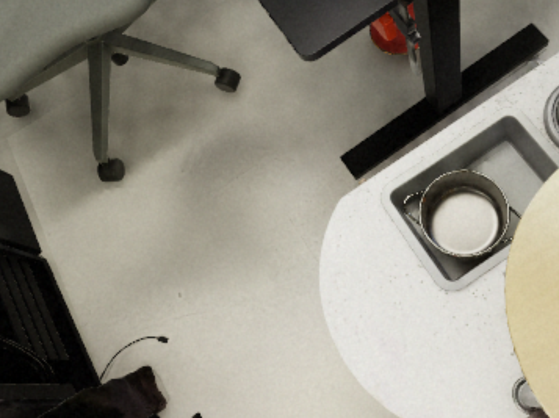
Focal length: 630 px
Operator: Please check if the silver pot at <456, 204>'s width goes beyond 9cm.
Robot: Yes.
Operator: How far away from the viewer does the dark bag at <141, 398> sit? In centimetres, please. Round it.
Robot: 137cm or so.
